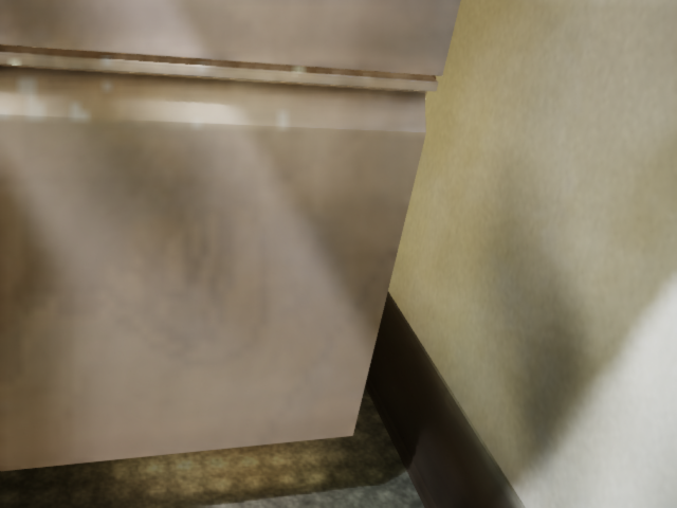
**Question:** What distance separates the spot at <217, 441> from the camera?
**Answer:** Approx. 63.1 centimeters

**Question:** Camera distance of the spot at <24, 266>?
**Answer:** Approx. 51.1 centimeters

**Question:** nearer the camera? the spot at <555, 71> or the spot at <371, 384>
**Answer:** The spot at <555, 71>

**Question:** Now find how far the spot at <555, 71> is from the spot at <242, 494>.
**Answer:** Approx. 40.9 centimeters

